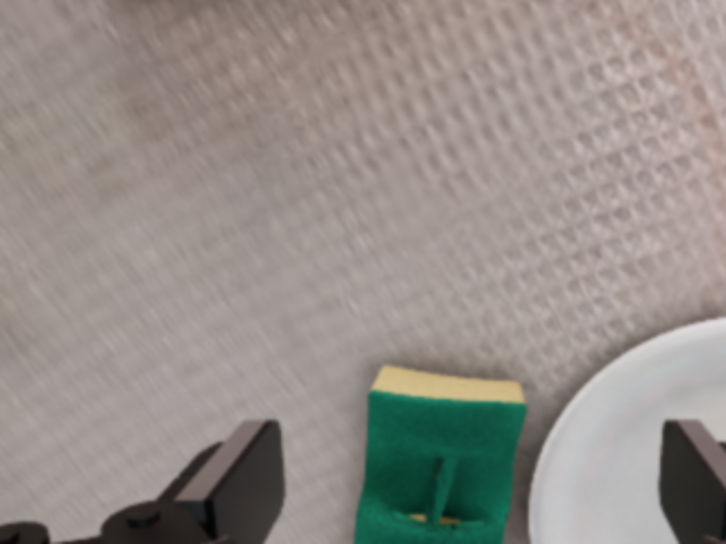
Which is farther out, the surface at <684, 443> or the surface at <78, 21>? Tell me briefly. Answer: Looks like the surface at <78, 21>.
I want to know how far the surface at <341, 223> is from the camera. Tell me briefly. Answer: 0.272 m or so.
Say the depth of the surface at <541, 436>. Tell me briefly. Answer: 0.273 m or so.
